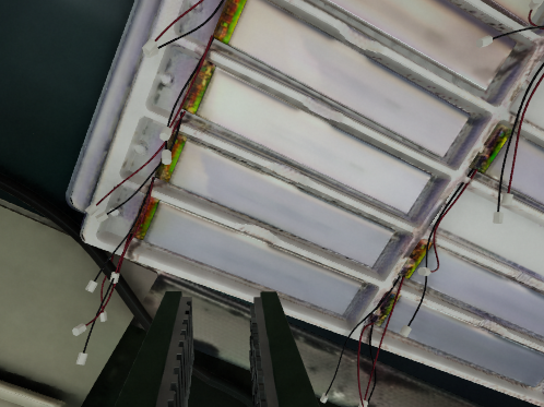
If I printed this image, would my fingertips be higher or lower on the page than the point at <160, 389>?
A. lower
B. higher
B
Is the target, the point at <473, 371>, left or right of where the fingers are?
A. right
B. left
A
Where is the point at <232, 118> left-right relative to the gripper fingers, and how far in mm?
right 4 mm
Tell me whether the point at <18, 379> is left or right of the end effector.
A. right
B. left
B
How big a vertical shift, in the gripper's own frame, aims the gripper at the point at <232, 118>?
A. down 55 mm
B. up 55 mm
B
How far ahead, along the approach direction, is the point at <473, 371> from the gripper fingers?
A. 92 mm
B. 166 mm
A
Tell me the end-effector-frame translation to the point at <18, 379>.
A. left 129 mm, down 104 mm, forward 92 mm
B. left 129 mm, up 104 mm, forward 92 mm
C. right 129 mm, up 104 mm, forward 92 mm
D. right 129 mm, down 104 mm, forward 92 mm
A
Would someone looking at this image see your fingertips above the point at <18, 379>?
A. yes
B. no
A
